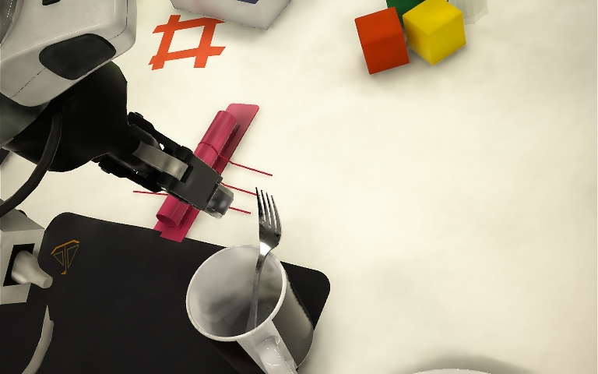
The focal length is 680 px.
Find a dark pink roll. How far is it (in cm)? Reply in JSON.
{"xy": [224, 135], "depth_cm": 79.6}
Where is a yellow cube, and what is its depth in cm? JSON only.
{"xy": [428, 19], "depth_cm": 76.8}
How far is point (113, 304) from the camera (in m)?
0.720
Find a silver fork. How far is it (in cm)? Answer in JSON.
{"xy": [265, 237], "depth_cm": 57.3}
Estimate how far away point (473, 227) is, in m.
0.654
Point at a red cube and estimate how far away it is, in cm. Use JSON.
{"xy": [392, 44], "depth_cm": 78.0}
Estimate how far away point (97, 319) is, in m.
0.714
